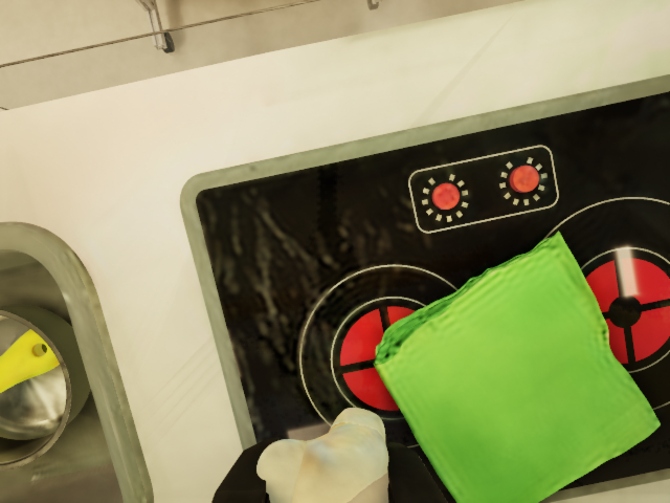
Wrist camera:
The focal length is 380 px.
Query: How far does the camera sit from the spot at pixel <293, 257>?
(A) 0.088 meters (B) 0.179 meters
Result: B
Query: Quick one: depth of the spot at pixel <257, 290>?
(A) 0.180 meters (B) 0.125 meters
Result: A
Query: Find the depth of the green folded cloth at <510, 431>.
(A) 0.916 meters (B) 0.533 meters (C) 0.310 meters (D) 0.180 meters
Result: D
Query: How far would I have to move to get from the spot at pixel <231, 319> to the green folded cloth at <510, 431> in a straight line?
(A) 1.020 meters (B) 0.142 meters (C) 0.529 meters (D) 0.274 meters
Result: B
